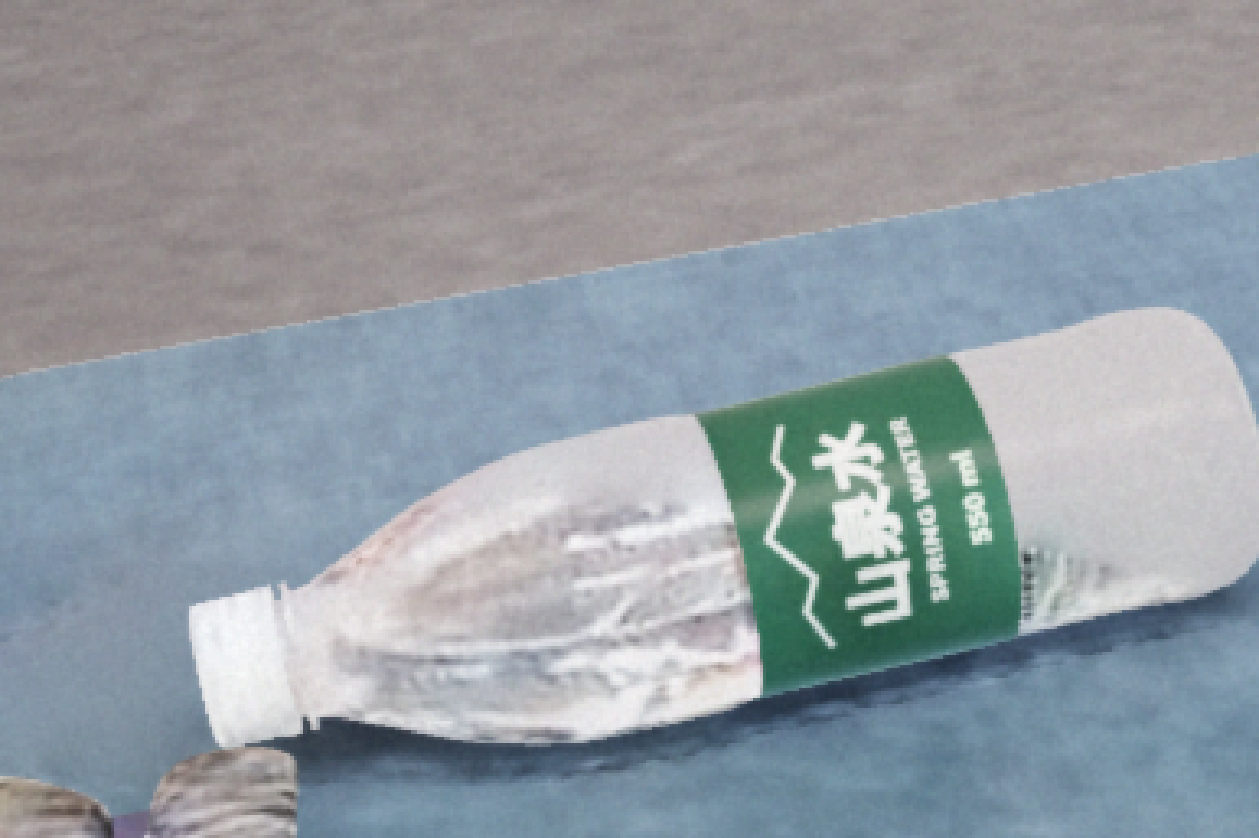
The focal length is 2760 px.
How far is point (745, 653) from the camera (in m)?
0.573
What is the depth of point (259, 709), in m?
0.574
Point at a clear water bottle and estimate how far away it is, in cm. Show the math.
Position in the image: (751, 503)
Opposite edges: (284, 662), (1256, 427)
Size in the image = √((1256 − 284)² + (662 − 427)²) = 1000 px
Physical size ≈ 21.0 cm
Depth = focal length × physical size ÷ size in the image = 2760 × 21.0 ÷ 1000 = 58.0 cm
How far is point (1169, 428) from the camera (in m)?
0.578
